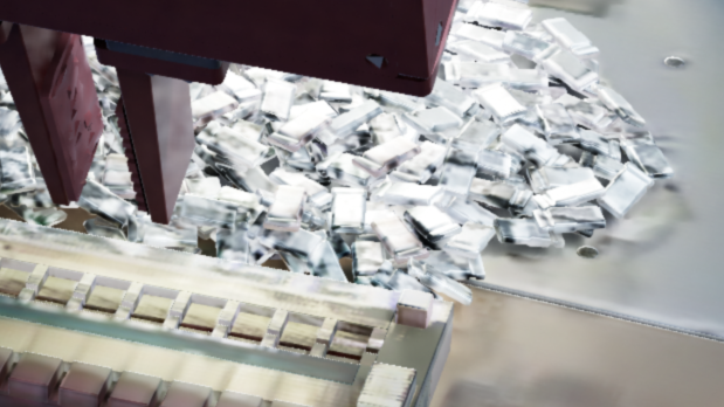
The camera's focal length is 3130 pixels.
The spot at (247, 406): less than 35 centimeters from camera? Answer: no
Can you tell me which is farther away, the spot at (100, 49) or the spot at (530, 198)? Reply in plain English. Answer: It would be the spot at (530, 198).
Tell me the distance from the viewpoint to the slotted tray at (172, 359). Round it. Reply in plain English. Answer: The camera is 72 centimeters from the slotted tray at (172, 359).
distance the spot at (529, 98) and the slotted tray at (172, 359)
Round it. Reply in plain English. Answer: Somewhere around 16 centimeters.
